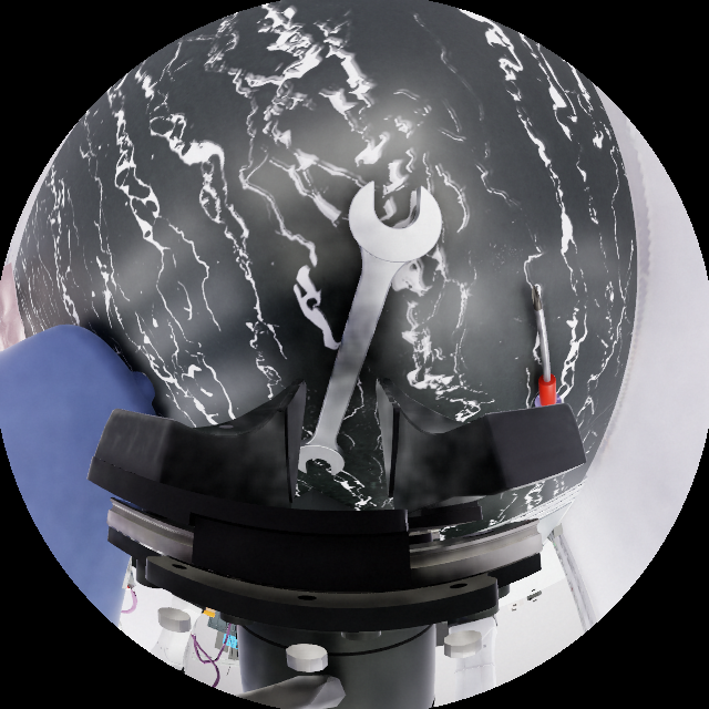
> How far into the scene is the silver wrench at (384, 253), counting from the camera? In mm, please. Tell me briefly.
118 millimeters.
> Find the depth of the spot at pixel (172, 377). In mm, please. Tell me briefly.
166 millimeters or so.
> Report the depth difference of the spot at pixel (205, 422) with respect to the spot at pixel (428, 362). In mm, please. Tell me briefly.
Close to 29 millimeters.
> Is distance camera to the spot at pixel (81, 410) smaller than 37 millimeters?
No
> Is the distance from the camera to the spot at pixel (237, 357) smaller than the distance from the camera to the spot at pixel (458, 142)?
No
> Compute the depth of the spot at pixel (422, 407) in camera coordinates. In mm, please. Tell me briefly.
Close to 95 millimeters.
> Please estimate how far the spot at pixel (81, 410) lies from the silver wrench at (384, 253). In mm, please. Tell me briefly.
The distance is about 210 millimeters.
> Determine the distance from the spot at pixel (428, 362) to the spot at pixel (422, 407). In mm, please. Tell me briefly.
Around 68 millimeters, point to point.
